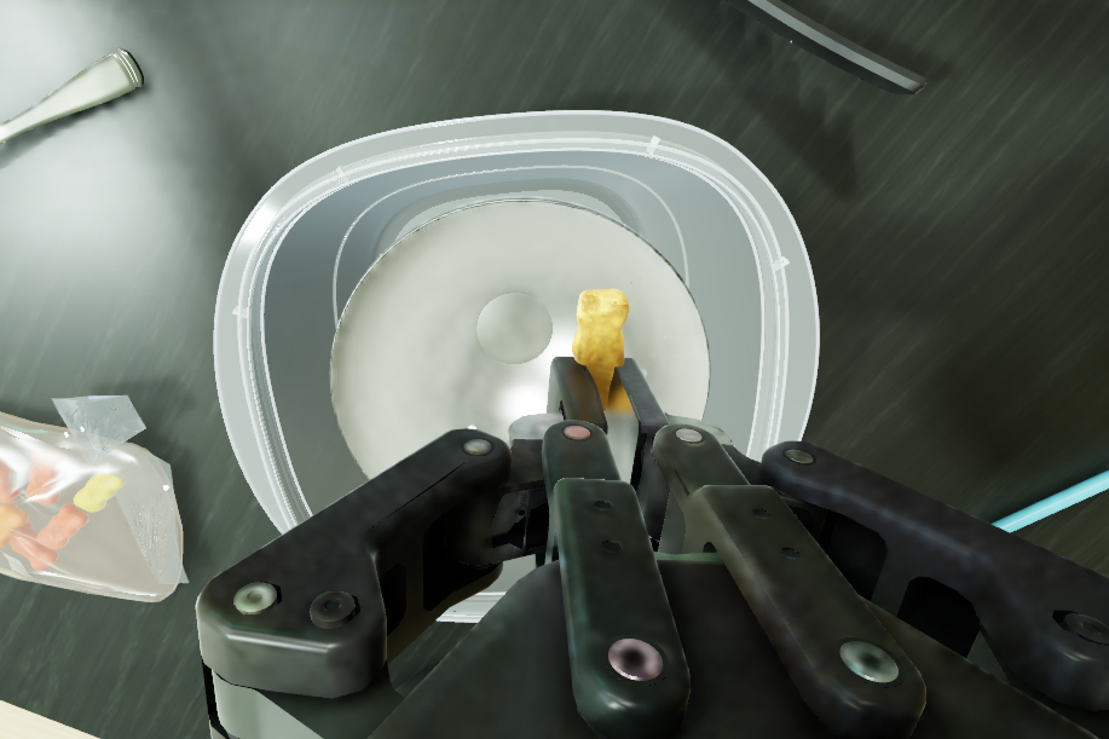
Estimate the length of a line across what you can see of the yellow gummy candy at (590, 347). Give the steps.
Real span ~ 1.2 cm
Endpoints: (572, 346), (623, 351)
Span in the image = sqrt((623 - 572)**2 + (351 - 346)**2) = 51 px
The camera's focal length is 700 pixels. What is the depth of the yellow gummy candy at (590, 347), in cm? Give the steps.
Depth = focal length * real span / span in the image = 700 * 1.2 / 51 = 16.5 cm
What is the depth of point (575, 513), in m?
0.097
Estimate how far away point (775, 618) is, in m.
0.083
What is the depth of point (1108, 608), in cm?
9.1
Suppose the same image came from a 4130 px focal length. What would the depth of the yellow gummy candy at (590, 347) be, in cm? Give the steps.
Depth = focal length * real span / span in the image = 4130 * 1.2 / 51 = 97.2 cm
